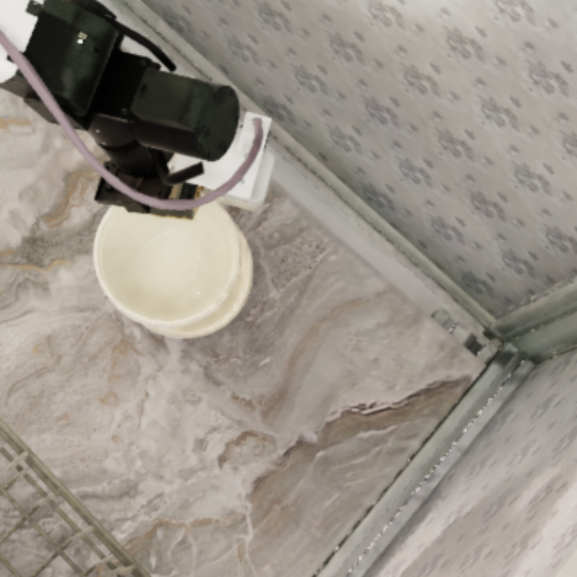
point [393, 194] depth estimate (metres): 2.9
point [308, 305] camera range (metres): 2.9
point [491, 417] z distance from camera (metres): 2.9
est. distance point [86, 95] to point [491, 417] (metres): 0.6
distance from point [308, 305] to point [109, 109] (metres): 0.5
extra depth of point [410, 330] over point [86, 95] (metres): 0.5
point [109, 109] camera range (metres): 2.4
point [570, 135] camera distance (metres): 2.5
